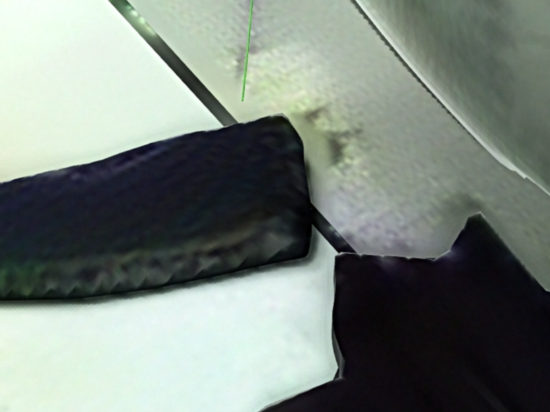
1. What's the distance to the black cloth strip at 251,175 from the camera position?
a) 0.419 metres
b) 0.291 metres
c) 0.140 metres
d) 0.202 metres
b
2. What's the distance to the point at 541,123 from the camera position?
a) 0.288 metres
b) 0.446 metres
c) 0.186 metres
a
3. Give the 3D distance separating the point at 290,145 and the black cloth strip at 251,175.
0.009 metres
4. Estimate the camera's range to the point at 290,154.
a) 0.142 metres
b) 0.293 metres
b
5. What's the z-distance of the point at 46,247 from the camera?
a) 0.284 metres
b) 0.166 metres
a
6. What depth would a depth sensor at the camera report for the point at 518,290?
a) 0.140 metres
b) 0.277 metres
b
